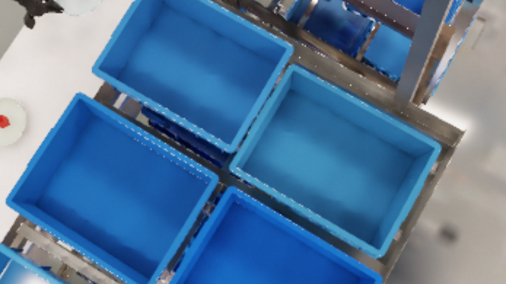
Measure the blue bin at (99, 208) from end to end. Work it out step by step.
True size ≈ 48.3 cm
Edge pixels: (39, 146), (185, 237)
Size in pixels = √((185 − 39)² + (237 − 146)²) = 172 px
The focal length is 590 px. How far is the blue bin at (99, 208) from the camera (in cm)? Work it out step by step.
Depth = focal length × true size ÷ size in pixels = 590 × 48.3 ÷ 172 = 165.7 cm
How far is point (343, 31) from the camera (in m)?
2.46
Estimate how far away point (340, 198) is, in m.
1.74
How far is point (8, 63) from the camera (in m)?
2.08
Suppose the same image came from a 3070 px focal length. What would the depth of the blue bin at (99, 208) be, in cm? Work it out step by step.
Depth = focal length × true size ÷ size in pixels = 3070 × 48.3 ÷ 172 = 862.1 cm
